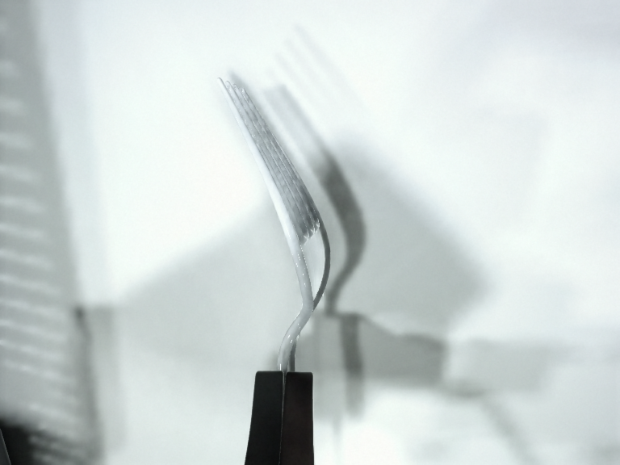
**Report the depth value at the spot at (534,429). Report lengths in inches. Digits only.**
5.7

**Could you work out the distance between the spot at (525,60) and the white fork seen at (284,194), in inches? Digits only.**
2.9

**I want to know how far the spot at (258,97) is from the spot at (461,95). Report lengths in inches. Digits only.**
2.2

**Quick one: depth of the spot at (419,36), in inches? Digits only.**
3.9

**Distance from the spot at (526,391) to the spot at (419,36), in inches? Digits only.**
4.9

